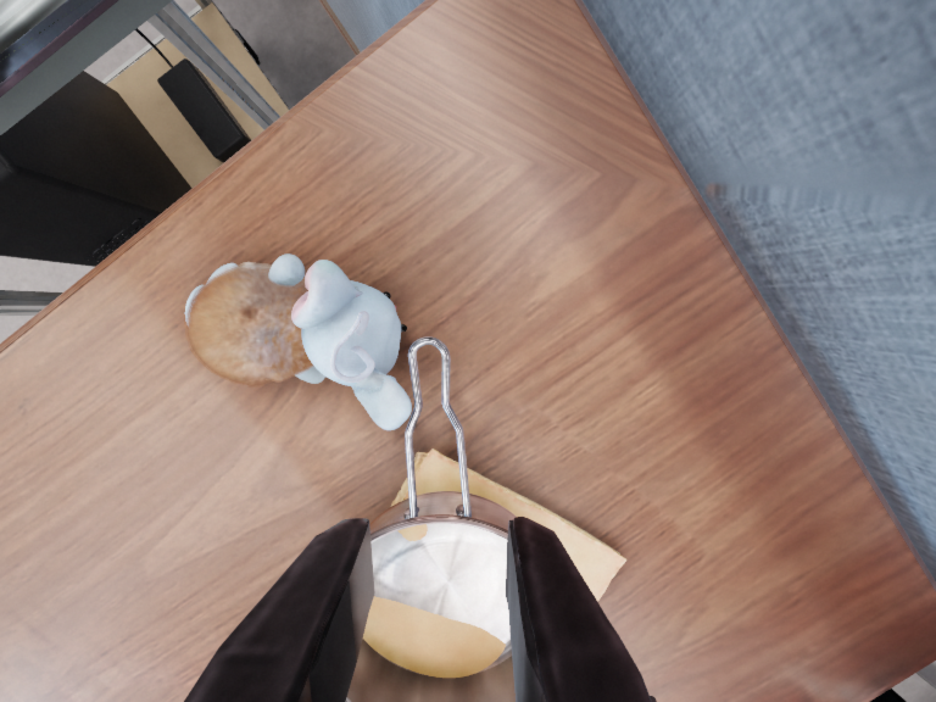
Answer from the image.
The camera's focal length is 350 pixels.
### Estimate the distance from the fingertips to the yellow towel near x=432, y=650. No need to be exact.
11 centimetres

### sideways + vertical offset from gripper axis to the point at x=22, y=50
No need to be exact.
16 centimetres to the left, 15 centimetres up

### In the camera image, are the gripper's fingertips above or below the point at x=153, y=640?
above

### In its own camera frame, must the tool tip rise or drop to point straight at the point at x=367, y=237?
up

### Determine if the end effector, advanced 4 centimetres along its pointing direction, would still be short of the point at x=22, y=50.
yes

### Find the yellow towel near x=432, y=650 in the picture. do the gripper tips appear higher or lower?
higher

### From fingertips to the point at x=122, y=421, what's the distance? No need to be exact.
16 centimetres

